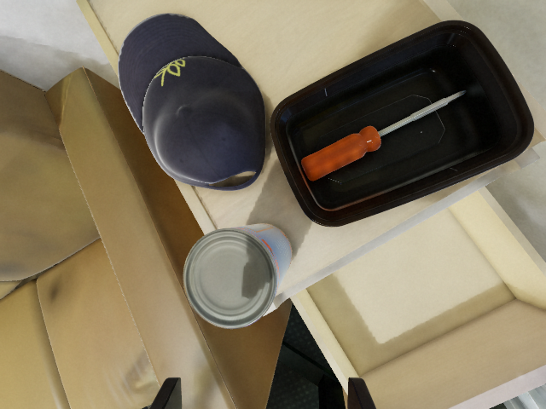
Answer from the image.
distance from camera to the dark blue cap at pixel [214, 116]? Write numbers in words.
twenty-two centimetres
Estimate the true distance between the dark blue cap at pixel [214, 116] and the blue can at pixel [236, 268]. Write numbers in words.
fifteen centimetres
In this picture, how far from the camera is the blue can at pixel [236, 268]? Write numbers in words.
sixteen centimetres
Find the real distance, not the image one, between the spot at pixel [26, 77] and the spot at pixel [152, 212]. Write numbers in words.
thirty-six centimetres
